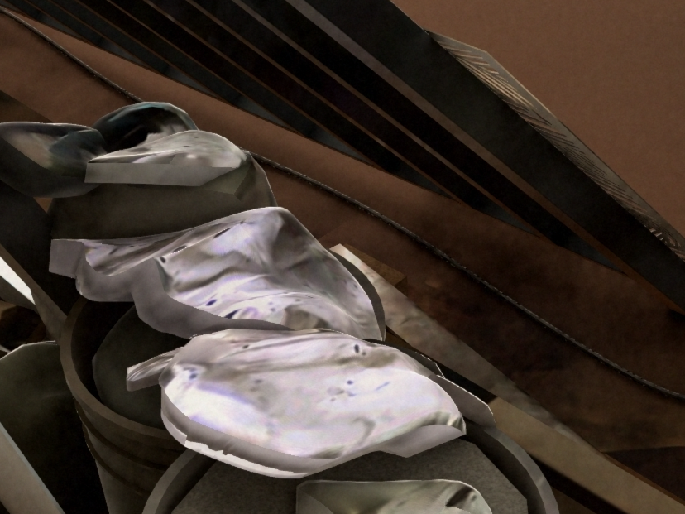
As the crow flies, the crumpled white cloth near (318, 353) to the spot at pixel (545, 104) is 3.6 ft.
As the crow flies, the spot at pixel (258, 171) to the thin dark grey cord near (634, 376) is 1.9 ft.
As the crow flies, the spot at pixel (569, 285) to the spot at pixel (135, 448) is 2.5 ft.
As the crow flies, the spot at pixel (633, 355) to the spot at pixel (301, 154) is 1.9 ft.
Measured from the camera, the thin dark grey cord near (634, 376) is 6.8 ft away.
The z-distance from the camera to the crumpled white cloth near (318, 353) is 5.0 ft.
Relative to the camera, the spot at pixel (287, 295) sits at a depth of 5.2 ft.
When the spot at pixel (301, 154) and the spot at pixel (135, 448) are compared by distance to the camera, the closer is the spot at pixel (135, 448).
